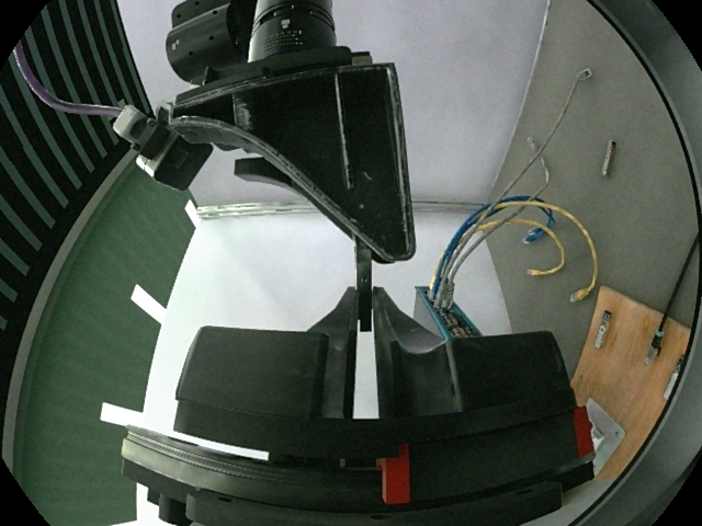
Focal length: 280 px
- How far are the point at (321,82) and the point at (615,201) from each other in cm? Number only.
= 44.6
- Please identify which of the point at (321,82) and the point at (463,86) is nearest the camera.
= point at (321,82)
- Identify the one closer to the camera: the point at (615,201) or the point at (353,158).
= point at (353,158)
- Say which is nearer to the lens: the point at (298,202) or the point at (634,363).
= point at (634,363)
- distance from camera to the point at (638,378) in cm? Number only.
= 19.8
